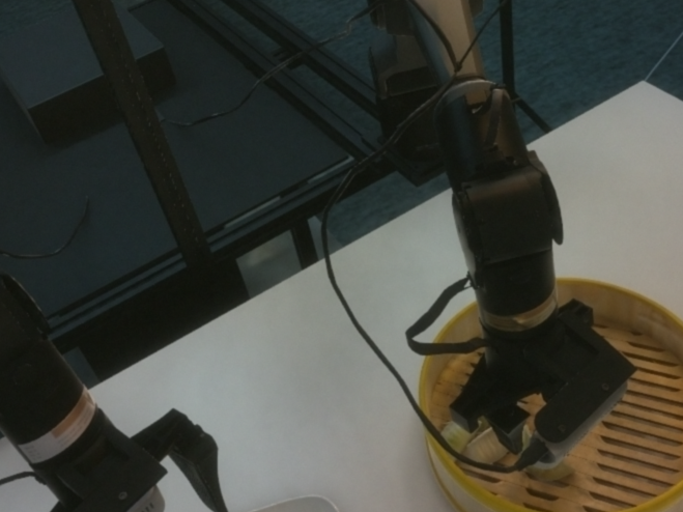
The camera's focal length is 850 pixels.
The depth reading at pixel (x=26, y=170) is 1279 mm.
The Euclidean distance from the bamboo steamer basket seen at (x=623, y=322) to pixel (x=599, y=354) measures 256 mm.
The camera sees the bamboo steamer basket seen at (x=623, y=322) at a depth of 832 mm.
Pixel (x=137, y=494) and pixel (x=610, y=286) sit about 492 mm from each other.
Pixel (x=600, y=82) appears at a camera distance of 2411 mm.
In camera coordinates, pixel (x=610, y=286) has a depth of 809 mm.
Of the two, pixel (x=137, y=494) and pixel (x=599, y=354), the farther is pixel (x=599, y=354).
